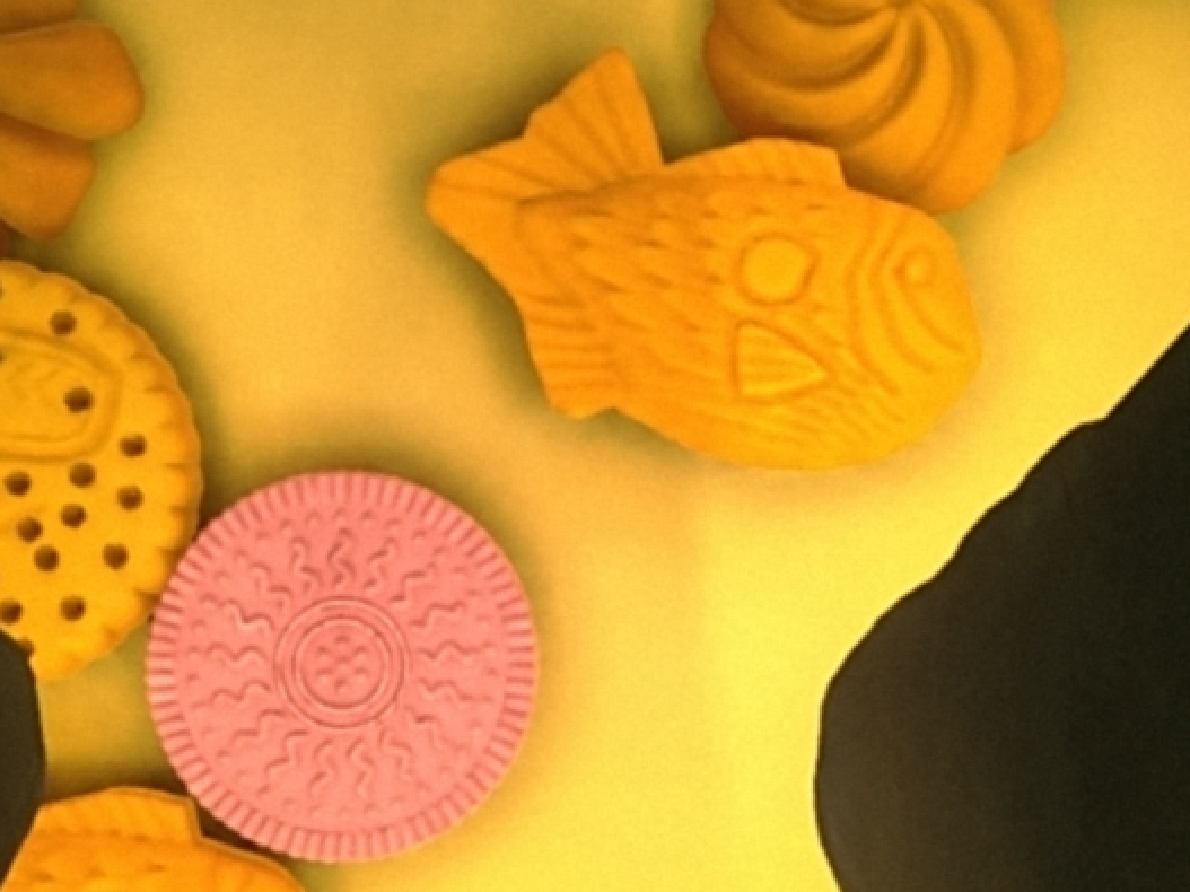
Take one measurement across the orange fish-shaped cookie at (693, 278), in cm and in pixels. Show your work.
Actual span ≈ 6.3 cm
Opposite edges: (447, 162), (955, 402)
Span in the image = √((955 - 447)² + (402 - 162)²) = 562 px
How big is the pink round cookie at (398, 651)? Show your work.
Actual span ≈ 4.4 cm
Opposite edges: (151, 714), (532, 618)
Span in the image = √((532 - 151)² + (714 - 618)²) = 393 px
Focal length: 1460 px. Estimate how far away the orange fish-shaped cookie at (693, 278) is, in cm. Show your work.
Depth = focal length × actual span / span in the image = 1460 × 6.3 / 562 = 16.4 cm
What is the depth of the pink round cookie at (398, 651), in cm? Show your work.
Depth = focal length × actual span / span in the image = 1460 × 4.4 / 393 = 16.3 cm
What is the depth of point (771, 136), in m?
0.171
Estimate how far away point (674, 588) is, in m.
0.176
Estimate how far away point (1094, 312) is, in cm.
17.9
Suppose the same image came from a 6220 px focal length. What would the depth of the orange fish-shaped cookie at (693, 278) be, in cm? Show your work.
Depth = focal length × actual span / span in the image = 6220 × 6.3 / 562 = 69.7 cm
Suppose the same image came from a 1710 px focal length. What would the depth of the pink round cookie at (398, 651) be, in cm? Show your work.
Depth = focal length × actual span / span in the image = 1710 × 4.4 / 393 = 19.1 cm
